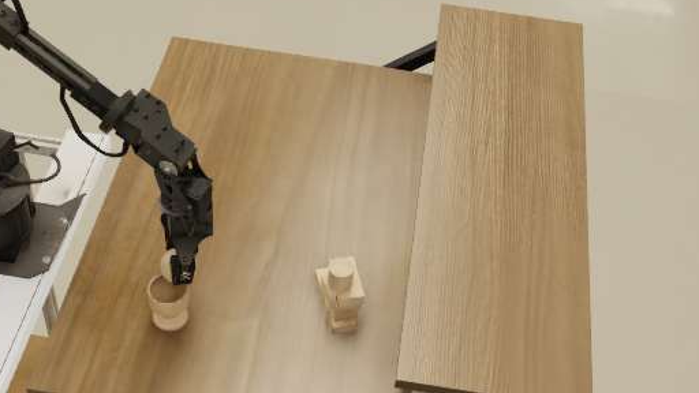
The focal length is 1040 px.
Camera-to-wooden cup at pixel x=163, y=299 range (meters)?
1.21 metres or so.
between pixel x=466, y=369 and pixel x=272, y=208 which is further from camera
My answer is pixel x=272, y=208.
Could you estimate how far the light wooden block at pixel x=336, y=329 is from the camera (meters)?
It's about 1.23 metres away.
